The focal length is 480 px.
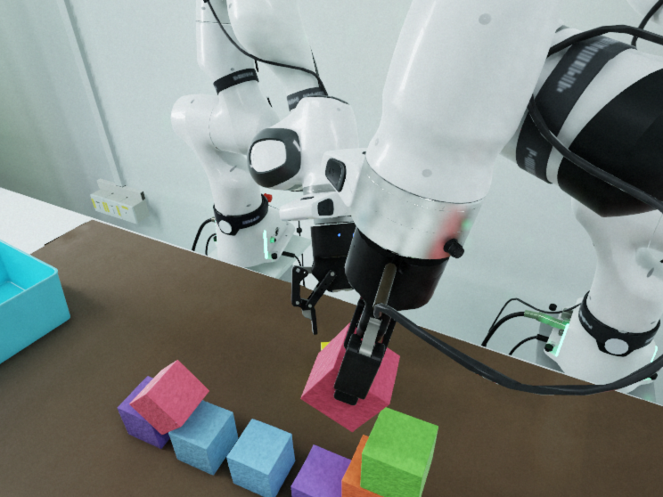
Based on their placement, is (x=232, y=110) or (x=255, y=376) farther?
(x=232, y=110)

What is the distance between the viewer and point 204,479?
647 millimetres

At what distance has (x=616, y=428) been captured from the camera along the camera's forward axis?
698mm

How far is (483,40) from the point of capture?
0.246 m

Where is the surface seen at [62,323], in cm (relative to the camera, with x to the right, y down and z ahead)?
(-50.3, 14.1, 90.3)

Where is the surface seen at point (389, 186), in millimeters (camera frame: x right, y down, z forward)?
(37, -39, 305)

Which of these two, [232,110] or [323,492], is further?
[232,110]

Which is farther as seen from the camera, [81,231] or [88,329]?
[81,231]

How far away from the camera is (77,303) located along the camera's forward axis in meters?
0.950

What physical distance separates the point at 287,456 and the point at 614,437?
468 mm

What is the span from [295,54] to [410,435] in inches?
23.13

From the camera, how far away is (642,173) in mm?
276

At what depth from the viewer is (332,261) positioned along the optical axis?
2.321 feet

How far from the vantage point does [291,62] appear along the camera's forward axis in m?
0.778

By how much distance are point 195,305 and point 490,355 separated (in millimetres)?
555

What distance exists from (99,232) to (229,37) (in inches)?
24.39

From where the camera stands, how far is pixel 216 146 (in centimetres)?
100.9

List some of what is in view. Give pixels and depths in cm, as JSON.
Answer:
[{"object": "green block", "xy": [396, 450], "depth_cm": 47.5}, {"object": "pinkish-red block", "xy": [175, 394], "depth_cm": 62.5}, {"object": "blue block", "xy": [269, 453], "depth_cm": 60.8}]
